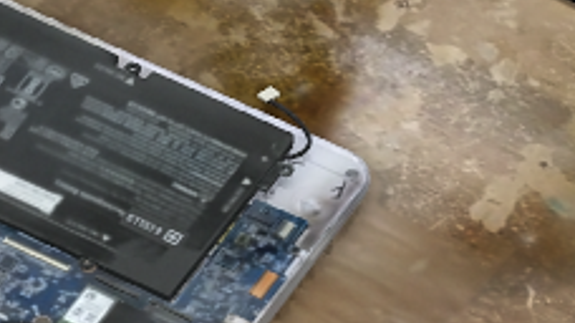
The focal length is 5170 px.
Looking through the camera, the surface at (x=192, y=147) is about 2.38 m away.
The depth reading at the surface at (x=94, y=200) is 2.36 m.
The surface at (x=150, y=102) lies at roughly 2.40 m from the camera.
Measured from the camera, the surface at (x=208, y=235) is 2.35 m away.
